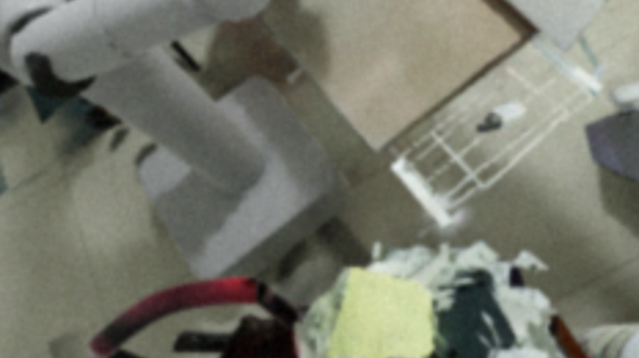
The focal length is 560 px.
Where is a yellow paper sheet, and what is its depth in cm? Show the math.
Pixel: (378, 315)
Opposite edges: (338, 320), (435, 347)
Span in the image = √((435 − 338)² + (347 − 320)²) = 101 px
Real span ≈ 15.6 cm
Depth = focal length × real span ÷ span in the image = 560 × 15.6 ÷ 101 = 86.5 cm
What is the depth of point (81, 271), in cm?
202.4
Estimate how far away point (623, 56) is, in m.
1.76
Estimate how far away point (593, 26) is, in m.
1.81
